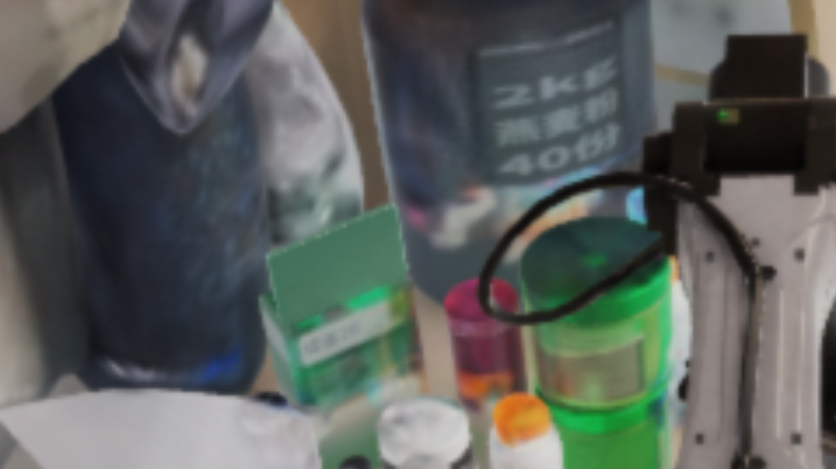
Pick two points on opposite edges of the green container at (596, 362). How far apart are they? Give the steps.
Real span ~ 9.2 cm
Edges: (535, 381), (674, 340)
Span in pixels = sqrt((674 - 535)**2 + (381 - 340)**2) = 145 px
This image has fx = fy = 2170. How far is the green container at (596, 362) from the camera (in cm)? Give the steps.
Depth = focal length * real span / span in pixels = 2170 * 9.2 / 145 = 137.7 cm
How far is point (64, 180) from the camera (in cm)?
135.4
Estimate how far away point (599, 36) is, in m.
1.447
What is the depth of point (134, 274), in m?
1.373
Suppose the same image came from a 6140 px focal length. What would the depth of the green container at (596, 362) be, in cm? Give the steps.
Depth = focal length * real span / span in pixels = 6140 * 9.2 / 145 = 389.6 cm
